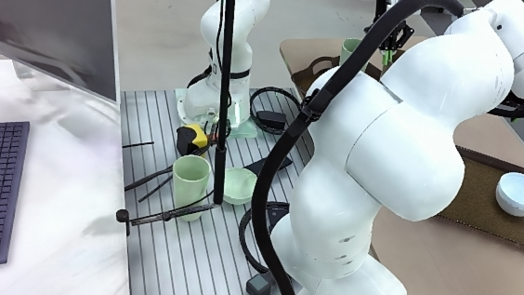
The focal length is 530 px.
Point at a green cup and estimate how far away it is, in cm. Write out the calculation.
Position in the image: (194, 174)
Edges: (191, 155), (191, 202)
Size in pixels = 202 - 155 = 47 px
Physical size ≈ 11.3 cm
Distance from the camera = focal length * physical size / size in pixels = 530 * 11.3 / 47 = 127.4 cm
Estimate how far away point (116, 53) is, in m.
1.229
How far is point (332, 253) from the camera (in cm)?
67.4
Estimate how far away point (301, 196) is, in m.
0.644
